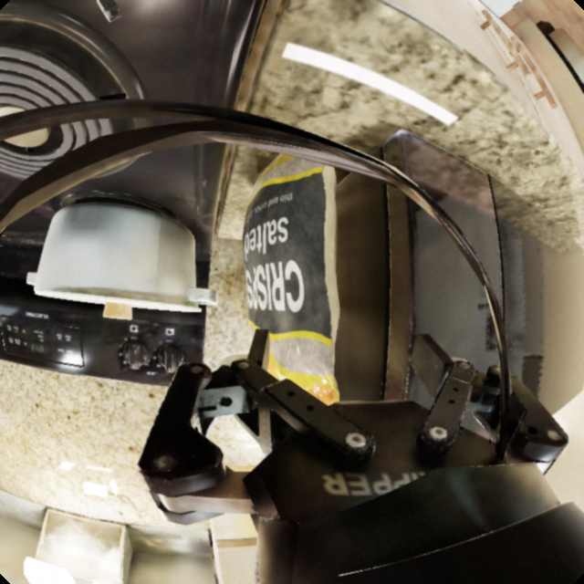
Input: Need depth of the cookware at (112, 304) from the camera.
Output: 32.3 cm
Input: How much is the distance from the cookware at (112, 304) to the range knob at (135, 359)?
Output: 18.3 cm
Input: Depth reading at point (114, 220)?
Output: 25.5 cm
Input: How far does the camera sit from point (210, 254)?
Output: 53.5 cm
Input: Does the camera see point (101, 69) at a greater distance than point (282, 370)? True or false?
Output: false
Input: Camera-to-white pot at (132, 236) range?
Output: 26.6 cm
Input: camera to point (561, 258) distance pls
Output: 32.1 cm
